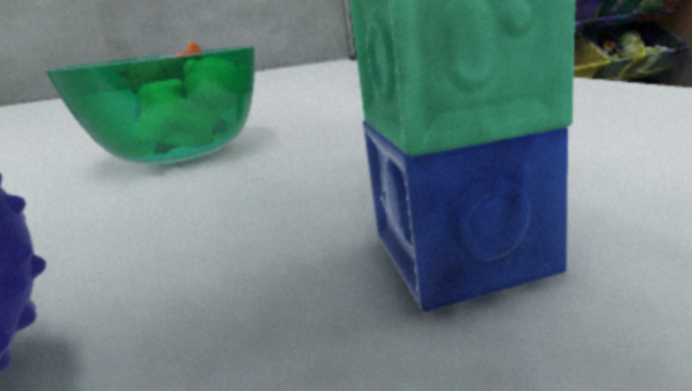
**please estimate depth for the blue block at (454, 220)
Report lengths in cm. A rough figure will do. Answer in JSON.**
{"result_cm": 12}

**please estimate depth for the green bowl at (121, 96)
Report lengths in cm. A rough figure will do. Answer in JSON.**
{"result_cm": 28}

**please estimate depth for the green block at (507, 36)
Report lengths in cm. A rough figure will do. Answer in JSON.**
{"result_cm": 10}

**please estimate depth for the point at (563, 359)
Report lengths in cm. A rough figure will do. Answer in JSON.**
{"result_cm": 11}

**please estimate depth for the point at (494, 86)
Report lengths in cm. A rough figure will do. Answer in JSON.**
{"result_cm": 11}

